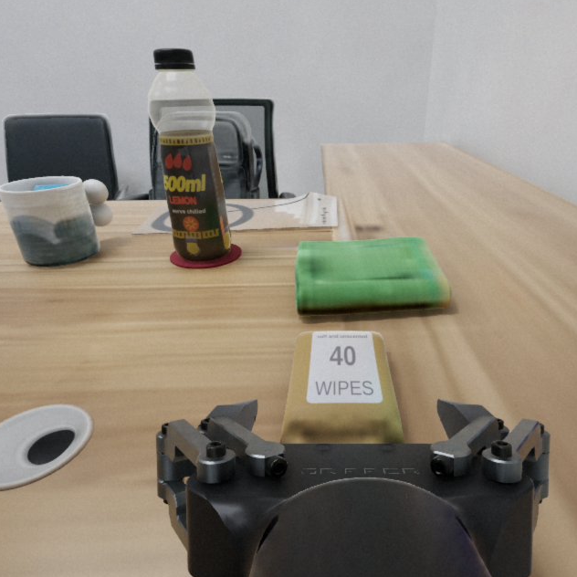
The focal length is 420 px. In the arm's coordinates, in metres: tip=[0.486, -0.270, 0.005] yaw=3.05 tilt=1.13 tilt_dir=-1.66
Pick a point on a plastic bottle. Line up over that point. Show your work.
Plastic bottle: at (192, 144)
Where the gripper would land: (344, 444)
Error right in the picture ≈ -0.162 m
Error up in the picture ≈ 0.320 m
Picture right, in the arm's axes = (cos(yaw), sin(yaw)) = (cos(3.05), sin(3.05)) = (-0.996, 0.091)
Picture up, in the arm's axes = (-sin(yaw), cos(yaw)) = (-0.091, -0.996)
Move = error right × picture right + error up × picture up = -0.162 × (-0.996, 0.091) + 0.320 × (-0.091, -0.996) = (0.132, -0.333) m
New position = tip + move = (0.486, -0.270) + (0.132, -0.333) = (0.618, -0.603) m
Distance to move = √(0.132² + (-0.333)²) = 0.358 m
Lined up before moving (within 0.02 m)? 0.358 ≥ 0.02, so no
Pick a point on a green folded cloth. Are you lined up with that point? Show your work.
Green folded cloth: at (350, 282)
Where the gripper would land: (344, 444)
Error right in the picture ≈ 0.011 m
Error up in the picture ≈ 0.198 m
Picture right, in the arm's axes = (cos(yaw), sin(yaw)) = (cos(3.05), sin(3.05)) = (-0.996, 0.091)
Picture up, in the arm's axes = (-sin(yaw), cos(yaw)) = (-0.091, -0.996)
Move = error right × picture right + error up × picture up = 0.011 × (-0.996, 0.091) + 0.198 × (-0.091, -0.996) = (-0.029, -0.196) m
New position = tip + move = (0.486, -0.270) + (-0.029, -0.196) = (0.457, -0.466) m
Distance to move = √((-0.029)² + (-0.196)²) = 0.198 m
Lined up (within 0.02 m)? 0.198 ≥ 0.02, so no
